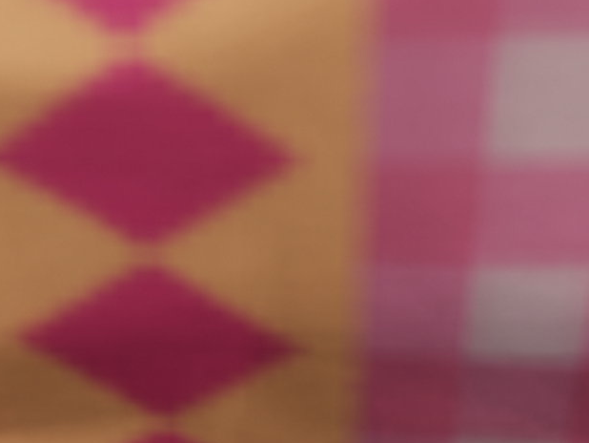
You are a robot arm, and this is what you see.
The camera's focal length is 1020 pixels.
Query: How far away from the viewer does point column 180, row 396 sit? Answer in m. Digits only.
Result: 0.091
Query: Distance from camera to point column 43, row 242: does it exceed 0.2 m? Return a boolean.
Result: False
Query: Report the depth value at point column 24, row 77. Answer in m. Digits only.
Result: 0.075
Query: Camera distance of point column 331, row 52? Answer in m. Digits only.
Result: 0.072
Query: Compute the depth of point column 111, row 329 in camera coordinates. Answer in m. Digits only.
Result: 0.087
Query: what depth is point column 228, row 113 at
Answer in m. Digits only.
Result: 0.075
